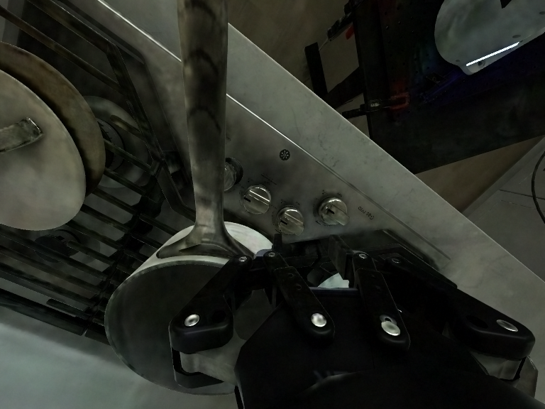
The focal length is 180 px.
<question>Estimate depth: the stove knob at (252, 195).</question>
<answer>25.2 centimetres</answer>
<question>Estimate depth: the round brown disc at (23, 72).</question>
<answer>19.3 centimetres</answer>
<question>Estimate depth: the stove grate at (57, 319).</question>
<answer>32.4 centimetres</answer>
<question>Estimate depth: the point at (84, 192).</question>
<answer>23.1 centimetres</answer>
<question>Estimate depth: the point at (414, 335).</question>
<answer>6.8 centimetres</answer>
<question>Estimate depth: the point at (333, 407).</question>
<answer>3.2 centimetres</answer>
